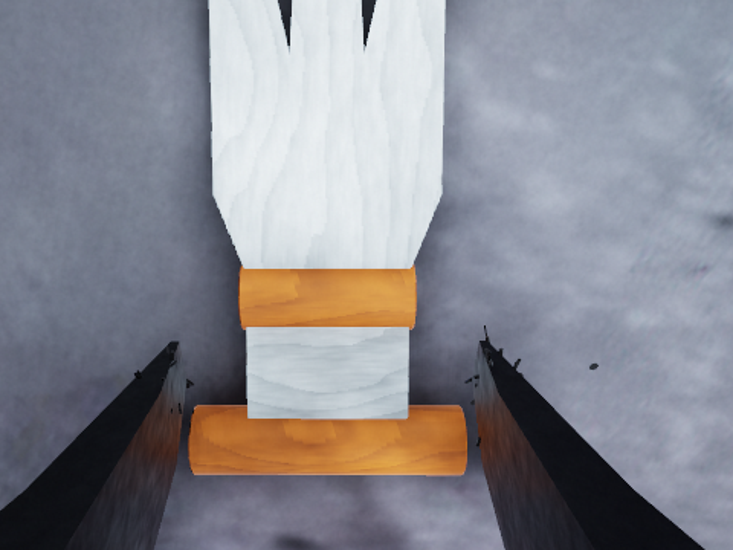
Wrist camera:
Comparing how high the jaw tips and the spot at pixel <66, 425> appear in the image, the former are higher.
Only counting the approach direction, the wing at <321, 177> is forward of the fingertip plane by 2.6 centimeters.
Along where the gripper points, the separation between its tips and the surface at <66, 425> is 0.9 centimeters.
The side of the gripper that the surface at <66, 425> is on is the left.
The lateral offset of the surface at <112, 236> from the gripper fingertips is 4.6 centimeters left.
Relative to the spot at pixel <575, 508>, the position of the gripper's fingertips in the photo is higher.
